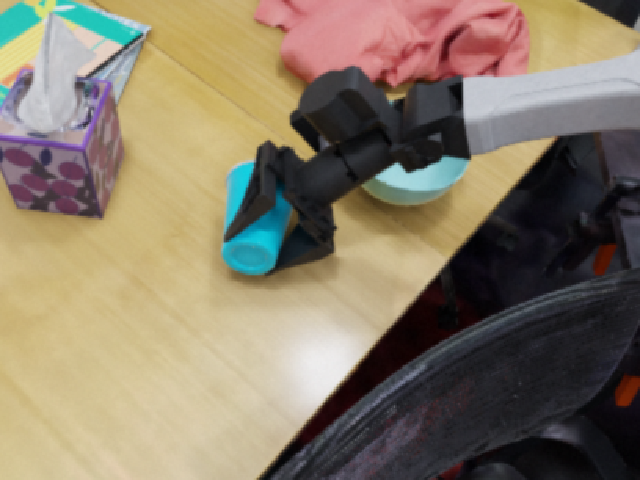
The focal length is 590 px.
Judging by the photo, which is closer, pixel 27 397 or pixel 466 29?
pixel 27 397

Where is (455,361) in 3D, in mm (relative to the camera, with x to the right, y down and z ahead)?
(122, 109, 532)

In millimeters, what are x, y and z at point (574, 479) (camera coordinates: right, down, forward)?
(600, 563, 1396)

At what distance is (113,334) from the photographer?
0.657 meters

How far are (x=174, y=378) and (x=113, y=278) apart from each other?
14.9 centimetres

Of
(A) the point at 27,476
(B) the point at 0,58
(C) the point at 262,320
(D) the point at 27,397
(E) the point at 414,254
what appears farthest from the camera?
(B) the point at 0,58

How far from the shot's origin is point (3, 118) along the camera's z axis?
644 mm

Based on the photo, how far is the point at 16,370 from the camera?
2.033ft

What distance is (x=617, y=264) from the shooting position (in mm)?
1792

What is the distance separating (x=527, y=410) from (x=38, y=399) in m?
0.535

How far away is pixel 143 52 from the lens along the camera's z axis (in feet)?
3.060

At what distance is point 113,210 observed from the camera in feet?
2.467

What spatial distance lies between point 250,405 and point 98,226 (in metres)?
0.299

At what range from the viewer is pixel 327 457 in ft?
1.476

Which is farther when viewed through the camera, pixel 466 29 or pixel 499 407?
pixel 466 29

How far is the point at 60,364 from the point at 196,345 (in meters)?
0.144

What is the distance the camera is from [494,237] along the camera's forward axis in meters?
1.783
